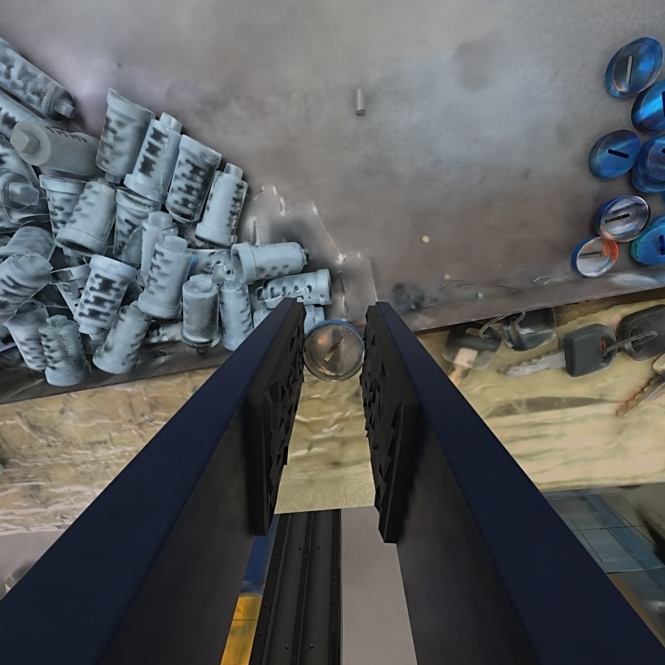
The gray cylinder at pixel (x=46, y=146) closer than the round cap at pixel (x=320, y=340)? No
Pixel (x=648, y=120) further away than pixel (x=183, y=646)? Yes
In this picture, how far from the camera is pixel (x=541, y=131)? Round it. Estimated at 5 inches.
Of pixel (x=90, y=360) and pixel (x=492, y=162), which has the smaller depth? Should be pixel (x=492, y=162).
